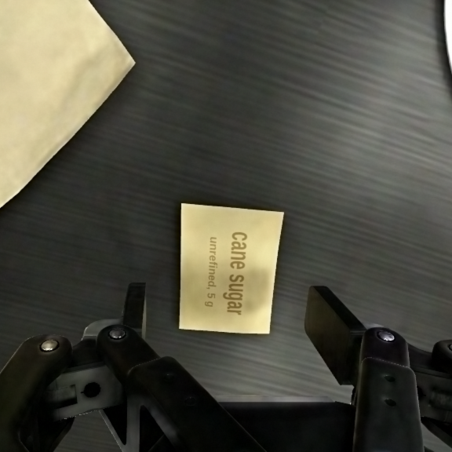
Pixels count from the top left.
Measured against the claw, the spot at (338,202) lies right.
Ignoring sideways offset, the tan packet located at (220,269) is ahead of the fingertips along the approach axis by 1.3 centimetres.
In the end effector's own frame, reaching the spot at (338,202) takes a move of 5.5 centimetres to the right, 3.7 centimetres up and 1.9 centimetres forward.
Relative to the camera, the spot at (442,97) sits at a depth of 16.8 centimetres.
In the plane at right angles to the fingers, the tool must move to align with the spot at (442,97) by 9.5 centimetres to the right and 8.2 centimetres up.
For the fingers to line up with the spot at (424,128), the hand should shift 9.0 centimetres to the right.
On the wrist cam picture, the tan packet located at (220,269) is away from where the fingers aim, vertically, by 0.7 centimetres up.
